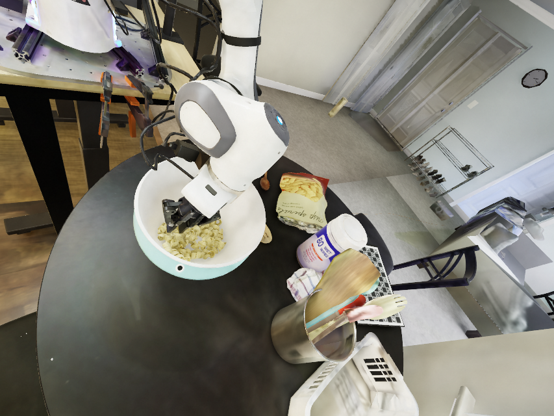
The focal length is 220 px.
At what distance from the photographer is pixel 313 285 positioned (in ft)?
2.252

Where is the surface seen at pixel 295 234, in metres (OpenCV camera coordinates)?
(0.065, 0.096, 0.800)

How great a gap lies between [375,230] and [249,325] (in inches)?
52.24

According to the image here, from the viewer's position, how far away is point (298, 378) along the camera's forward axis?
1.776 ft

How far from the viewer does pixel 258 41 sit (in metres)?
0.370

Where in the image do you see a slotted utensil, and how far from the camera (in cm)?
(386,304), 50.0 cm

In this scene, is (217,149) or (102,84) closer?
(217,149)

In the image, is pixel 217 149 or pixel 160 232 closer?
pixel 217 149

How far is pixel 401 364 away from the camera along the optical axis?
71.9cm

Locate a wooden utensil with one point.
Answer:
(342, 272)

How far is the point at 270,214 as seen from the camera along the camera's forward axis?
0.795 m

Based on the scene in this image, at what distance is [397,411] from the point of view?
53.8 centimetres

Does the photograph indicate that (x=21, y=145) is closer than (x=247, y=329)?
No

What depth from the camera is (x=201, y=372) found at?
0.453 meters

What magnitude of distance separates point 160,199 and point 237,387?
45.3 cm

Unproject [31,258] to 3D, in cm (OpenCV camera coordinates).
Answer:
(-110.3, 22.6, 97.4)

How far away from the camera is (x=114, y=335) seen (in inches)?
16.43

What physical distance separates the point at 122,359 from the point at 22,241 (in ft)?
3.485

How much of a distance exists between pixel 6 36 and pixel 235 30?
56.3cm

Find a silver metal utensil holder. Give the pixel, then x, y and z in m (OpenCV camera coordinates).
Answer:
(293, 346), at (0.037, 0.304, 0.492)

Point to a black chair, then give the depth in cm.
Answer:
(382, 246), 155.7 cm
